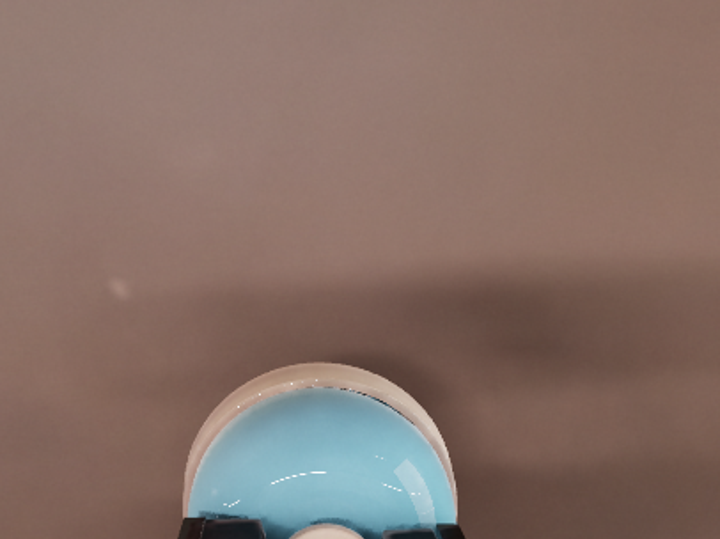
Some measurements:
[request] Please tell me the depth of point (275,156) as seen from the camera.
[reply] About 22.0 cm.
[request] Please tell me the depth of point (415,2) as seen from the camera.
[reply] About 21.7 cm.
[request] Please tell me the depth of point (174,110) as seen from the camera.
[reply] About 21.6 cm.
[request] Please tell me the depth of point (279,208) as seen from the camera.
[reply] About 22.2 cm.
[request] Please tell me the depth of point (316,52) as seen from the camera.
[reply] About 21.7 cm.
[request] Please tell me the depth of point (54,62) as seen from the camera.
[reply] About 21.2 cm.
